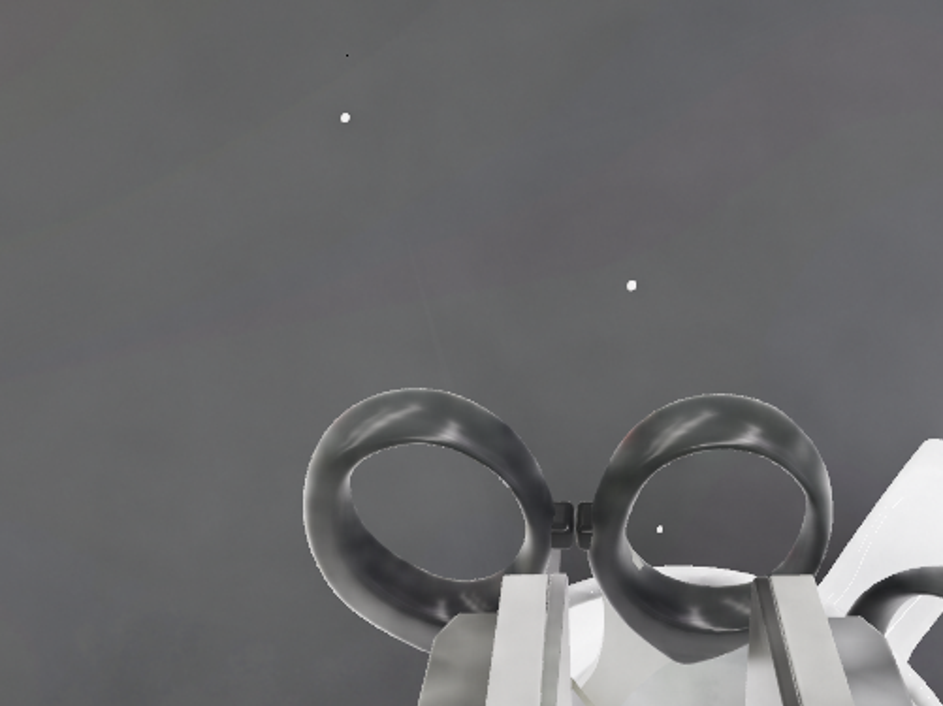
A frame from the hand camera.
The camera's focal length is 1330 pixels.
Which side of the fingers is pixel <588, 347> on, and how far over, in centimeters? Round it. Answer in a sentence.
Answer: The sideways correction needed to align the end effector with pixel <588, 347> is 1 centimeter to the left.
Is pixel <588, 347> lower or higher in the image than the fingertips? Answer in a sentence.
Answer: In the image, pixel <588, 347> appears higher than the fingertips.
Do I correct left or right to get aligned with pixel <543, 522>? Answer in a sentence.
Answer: To line up with pixel <543, 522>, the gripper must shift left.
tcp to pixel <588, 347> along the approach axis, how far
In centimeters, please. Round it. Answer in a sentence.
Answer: To be level with pixel <588, 347>, the gripper must still advance 16 centimeters.
